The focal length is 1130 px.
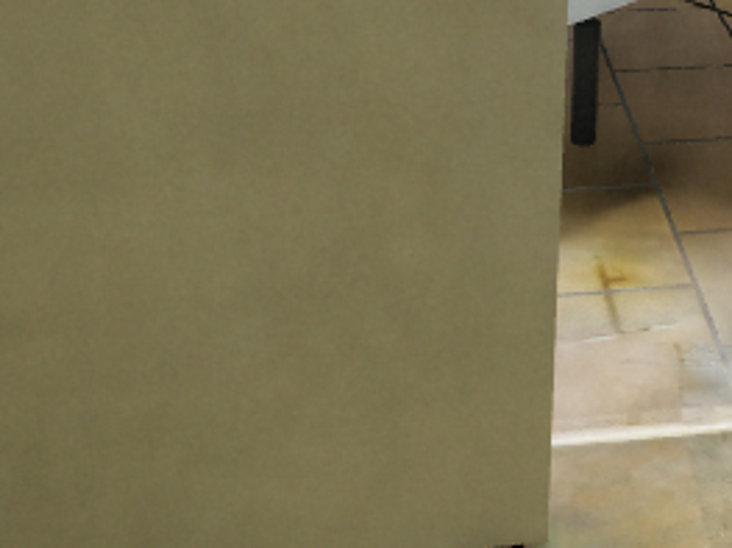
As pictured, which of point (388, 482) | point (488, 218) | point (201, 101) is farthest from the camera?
point (388, 482)

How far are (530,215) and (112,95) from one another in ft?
0.912

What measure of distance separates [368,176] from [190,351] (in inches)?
7.54

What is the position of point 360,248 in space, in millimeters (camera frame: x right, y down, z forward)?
(-3, -17, 786)

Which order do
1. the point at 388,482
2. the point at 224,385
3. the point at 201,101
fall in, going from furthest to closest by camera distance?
the point at 388,482 > the point at 224,385 > the point at 201,101

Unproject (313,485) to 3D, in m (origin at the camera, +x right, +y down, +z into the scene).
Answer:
(-0.041, 0.169, 0.917)

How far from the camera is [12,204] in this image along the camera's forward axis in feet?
2.495

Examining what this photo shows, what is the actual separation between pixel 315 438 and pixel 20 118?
1.055ft

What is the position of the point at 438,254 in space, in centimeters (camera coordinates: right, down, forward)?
(5.1, -1.4, 79.0)

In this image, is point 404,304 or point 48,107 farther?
point 404,304

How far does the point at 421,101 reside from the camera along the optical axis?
72.2 cm

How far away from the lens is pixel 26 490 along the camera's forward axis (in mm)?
908

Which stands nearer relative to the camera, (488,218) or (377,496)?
(488,218)

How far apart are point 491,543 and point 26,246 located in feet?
1.482

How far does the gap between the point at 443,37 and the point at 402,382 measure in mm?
279

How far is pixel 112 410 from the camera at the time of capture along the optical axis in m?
0.864

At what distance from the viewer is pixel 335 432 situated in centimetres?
88.4

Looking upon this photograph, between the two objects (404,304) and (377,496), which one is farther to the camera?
(377,496)

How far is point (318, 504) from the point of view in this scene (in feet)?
3.050

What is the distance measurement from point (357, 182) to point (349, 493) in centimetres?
29.2

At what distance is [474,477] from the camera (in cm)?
91.8

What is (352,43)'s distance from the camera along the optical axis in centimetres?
69.9

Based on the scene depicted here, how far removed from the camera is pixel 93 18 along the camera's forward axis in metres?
0.689
